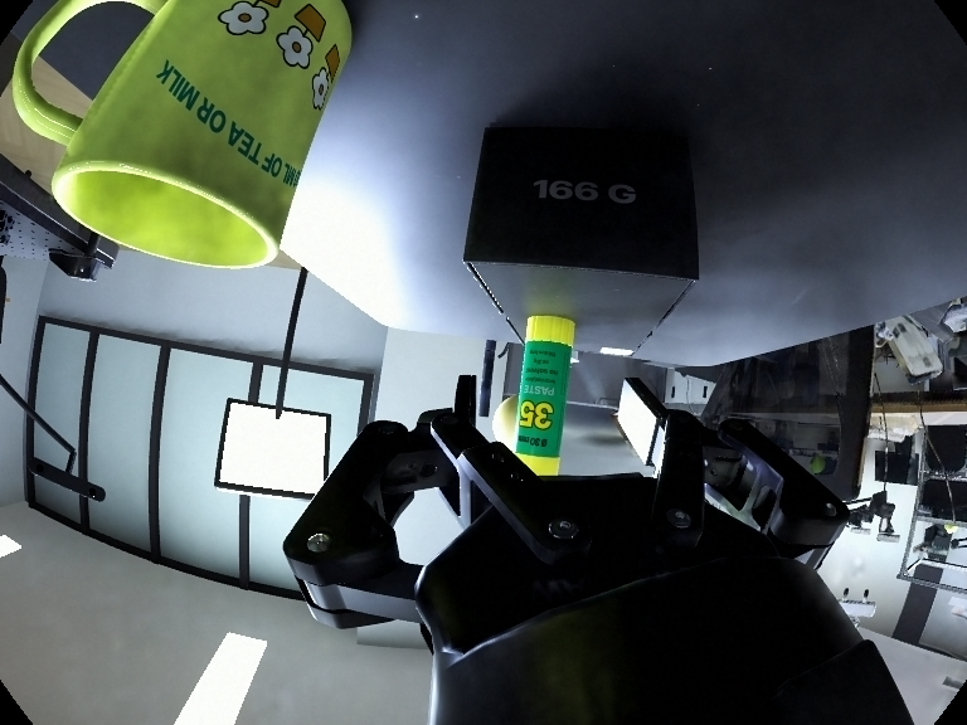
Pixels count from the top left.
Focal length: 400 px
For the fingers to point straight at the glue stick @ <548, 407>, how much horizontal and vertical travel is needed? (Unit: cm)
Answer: Right by 1.0 centimetres; down by 3.4 centimetres
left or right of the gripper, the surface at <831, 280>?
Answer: Right
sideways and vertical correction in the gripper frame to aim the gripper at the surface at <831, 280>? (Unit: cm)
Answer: Right by 27.1 centimetres; up by 5.3 centimetres
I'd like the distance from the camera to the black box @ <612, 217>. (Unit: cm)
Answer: 15.5 centimetres
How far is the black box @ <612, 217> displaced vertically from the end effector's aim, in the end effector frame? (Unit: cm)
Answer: Up by 7.6 centimetres
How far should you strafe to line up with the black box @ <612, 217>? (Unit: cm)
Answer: Right by 2.6 centimetres
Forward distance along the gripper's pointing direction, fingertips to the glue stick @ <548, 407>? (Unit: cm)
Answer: 5.0 centimetres
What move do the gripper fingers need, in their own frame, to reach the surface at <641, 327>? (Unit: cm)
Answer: Right by 7.0 centimetres; up by 1.0 centimetres; forward by 7.0 centimetres
